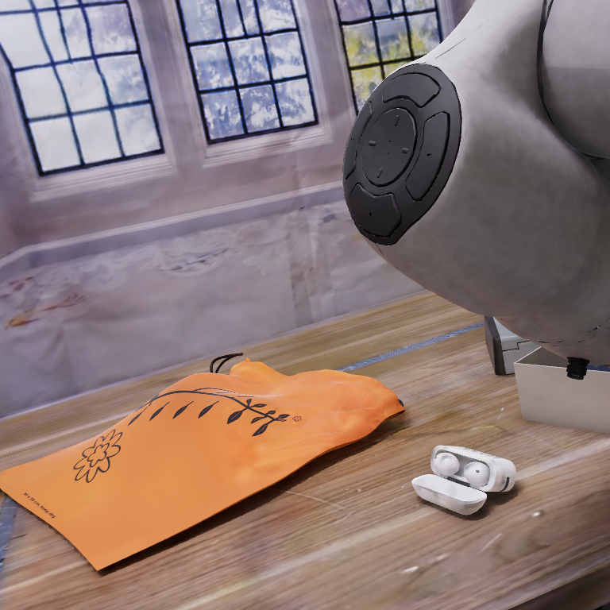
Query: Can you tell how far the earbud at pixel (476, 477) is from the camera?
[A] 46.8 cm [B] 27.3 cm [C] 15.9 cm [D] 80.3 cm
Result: [A] 46.8 cm
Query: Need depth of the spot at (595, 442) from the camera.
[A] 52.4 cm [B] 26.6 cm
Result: [A] 52.4 cm
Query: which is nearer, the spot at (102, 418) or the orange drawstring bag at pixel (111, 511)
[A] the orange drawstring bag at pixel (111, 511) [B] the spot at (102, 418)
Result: [A] the orange drawstring bag at pixel (111, 511)
